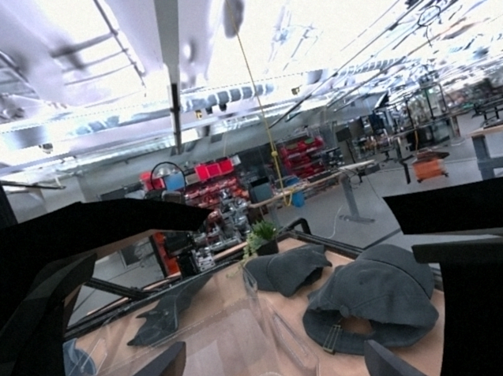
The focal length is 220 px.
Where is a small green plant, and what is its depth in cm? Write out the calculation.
Pixel: (260, 243)
Edge pixels: (247, 238), (278, 247)
Span in pixels = √((278 − 247)² + (247 − 238)²) = 32 px
Physical span ≈ 10.1 cm
Depth = focal length × physical span ÷ span in pixels = 220 × 10.1 ÷ 32 = 69.4 cm
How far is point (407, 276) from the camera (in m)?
0.32
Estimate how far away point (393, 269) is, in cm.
33.9
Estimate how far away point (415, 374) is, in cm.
7.7
